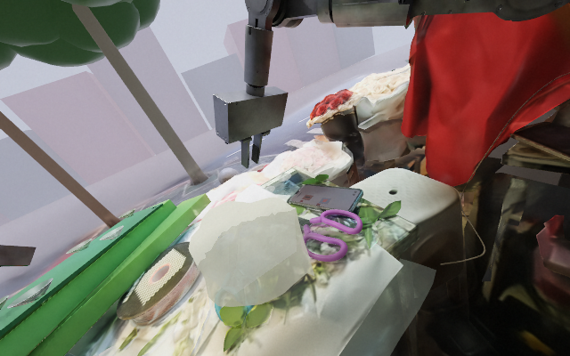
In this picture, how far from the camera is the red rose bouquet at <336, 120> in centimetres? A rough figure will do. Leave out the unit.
87
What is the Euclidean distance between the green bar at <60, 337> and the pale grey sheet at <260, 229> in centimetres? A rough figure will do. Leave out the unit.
32
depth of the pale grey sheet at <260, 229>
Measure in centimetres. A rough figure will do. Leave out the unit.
29
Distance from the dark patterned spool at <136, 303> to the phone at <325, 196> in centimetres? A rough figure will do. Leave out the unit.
39
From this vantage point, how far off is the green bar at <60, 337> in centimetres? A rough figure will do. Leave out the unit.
26
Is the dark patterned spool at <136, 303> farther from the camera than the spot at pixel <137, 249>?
No
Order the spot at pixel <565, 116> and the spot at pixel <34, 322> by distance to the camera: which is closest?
spot at pixel <34, 322>
